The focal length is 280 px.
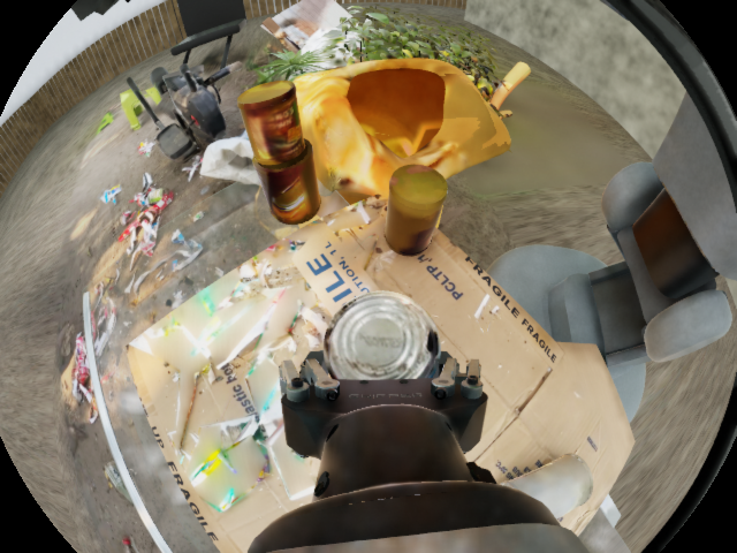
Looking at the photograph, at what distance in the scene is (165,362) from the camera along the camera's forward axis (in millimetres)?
297

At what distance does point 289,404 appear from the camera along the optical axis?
0.341 feet

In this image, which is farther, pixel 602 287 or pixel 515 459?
pixel 602 287

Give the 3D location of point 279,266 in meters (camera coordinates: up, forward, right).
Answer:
(0.014, 0.371, -0.124)

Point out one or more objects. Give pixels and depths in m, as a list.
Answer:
- red white litter (80, 363): 0.660 m
- brown can (263, 105): 0.239 m

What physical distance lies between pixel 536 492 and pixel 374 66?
665 millimetres

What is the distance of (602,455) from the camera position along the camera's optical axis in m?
0.23

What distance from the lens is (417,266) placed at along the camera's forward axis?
1.235 feet

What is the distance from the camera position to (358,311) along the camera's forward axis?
0.628 ft

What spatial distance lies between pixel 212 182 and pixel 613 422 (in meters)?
1.49

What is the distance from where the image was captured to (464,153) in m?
0.49

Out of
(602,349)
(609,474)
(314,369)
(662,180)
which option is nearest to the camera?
(314,369)

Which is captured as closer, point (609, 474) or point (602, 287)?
point (609, 474)

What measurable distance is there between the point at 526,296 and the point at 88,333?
90.2 cm

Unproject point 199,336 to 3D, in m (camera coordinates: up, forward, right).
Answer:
(-0.081, 0.318, -0.227)

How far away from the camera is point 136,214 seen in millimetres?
1000

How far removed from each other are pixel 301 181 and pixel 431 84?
0.56 metres

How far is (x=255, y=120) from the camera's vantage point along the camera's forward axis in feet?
0.83
